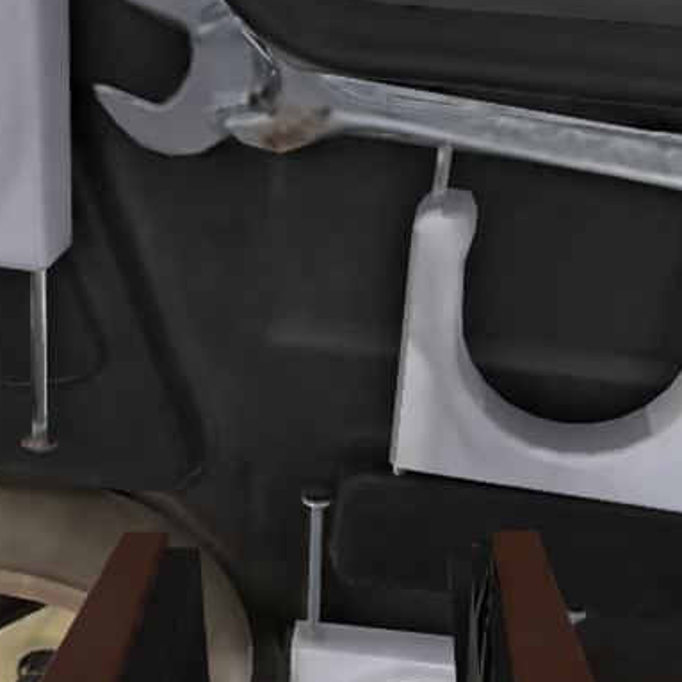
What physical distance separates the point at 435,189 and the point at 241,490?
0.074 metres

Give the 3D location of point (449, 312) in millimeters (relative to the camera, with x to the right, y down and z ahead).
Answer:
(17, -5, 172)

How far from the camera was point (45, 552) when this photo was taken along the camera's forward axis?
193 mm

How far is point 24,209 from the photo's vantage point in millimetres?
158

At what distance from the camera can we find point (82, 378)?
0.619 ft

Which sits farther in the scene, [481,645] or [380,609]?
[380,609]

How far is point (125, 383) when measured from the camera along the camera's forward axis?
18.9 cm

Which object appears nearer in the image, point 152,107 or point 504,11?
point 504,11

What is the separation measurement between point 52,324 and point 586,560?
0.335 feet

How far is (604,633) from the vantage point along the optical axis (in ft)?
0.699

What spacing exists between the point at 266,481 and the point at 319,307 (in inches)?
1.46

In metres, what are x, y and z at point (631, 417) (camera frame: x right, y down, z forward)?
(0.050, 0.013, 0.187)

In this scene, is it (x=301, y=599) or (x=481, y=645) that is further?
(x=301, y=599)

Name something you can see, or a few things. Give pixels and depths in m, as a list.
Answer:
- white plastic pipe clip [321, 654]: 0.212 m

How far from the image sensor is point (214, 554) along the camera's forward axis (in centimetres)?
21.6

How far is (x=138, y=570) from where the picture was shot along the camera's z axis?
9.5 centimetres

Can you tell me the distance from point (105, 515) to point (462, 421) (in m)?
0.071

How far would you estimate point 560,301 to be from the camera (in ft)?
0.613
